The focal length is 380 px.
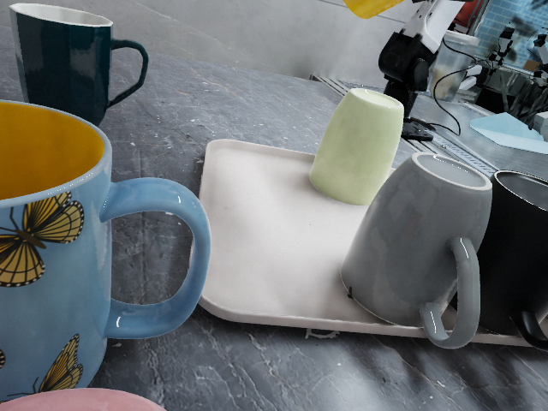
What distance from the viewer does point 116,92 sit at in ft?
1.78

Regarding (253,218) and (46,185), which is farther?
(253,218)

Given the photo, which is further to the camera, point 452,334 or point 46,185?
point 452,334

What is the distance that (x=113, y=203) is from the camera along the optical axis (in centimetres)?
14.0

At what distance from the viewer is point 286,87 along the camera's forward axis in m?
0.81

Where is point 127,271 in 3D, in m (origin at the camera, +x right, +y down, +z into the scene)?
(-0.098, 0.044, 0.250)

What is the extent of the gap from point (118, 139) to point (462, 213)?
0.35m

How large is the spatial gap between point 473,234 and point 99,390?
0.728 ft

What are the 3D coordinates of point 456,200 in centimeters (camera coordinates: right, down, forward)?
(10.8, -0.3, 22.1)

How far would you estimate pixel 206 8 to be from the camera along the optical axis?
85.4 cm

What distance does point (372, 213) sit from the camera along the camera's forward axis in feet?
0.84

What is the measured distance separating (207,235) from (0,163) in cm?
10.0

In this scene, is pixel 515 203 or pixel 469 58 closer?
pixel 515 203

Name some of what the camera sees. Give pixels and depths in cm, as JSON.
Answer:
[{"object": "light blue folded paper", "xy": [510, 135], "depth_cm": 89.7}, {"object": "grey mug", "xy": [418, 281], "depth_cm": 23.9}, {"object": "light green mug", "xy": [375, 119], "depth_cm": 35.8}, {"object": "dark teal mug", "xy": [69, 44], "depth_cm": 33.4}]

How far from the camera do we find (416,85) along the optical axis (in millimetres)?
694

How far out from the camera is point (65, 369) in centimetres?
15.1

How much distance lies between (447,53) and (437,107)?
6.78 inches

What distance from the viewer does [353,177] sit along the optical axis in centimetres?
38.2
